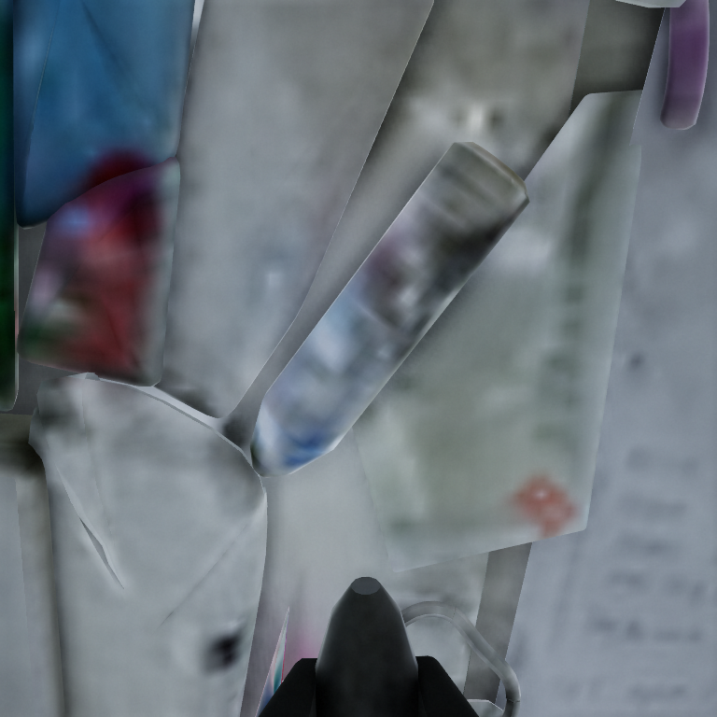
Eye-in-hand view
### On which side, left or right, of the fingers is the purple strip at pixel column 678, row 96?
right

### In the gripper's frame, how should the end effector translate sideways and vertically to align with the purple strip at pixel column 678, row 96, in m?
right 0.055 m, up 0.085 m

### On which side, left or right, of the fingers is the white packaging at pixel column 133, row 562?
left

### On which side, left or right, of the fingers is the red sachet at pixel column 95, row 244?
left

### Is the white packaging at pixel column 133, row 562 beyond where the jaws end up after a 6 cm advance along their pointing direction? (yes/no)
no

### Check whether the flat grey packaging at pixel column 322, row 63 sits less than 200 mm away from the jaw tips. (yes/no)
yes

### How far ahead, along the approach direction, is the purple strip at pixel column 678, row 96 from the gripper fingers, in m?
0.047 m

